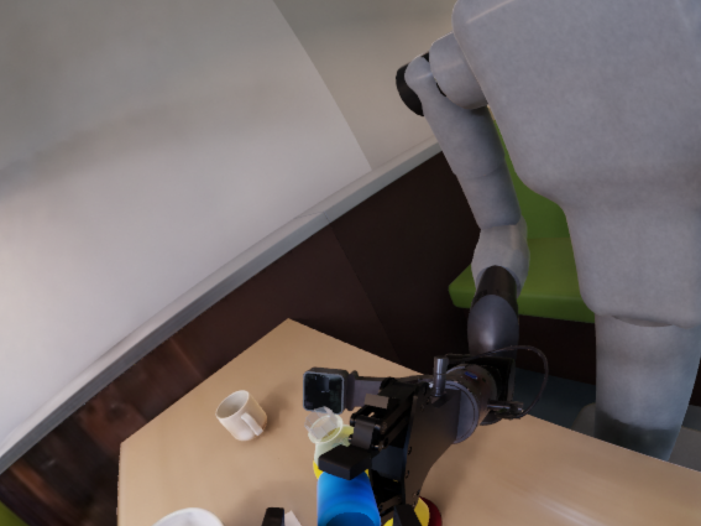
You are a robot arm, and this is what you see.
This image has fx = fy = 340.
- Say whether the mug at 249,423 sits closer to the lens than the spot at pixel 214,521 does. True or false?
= false
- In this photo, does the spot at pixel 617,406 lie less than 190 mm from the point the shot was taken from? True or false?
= false
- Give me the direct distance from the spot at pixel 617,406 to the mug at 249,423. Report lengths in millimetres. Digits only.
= 613
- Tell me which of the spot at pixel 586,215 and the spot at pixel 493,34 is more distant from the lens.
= spot at pixel 586,215
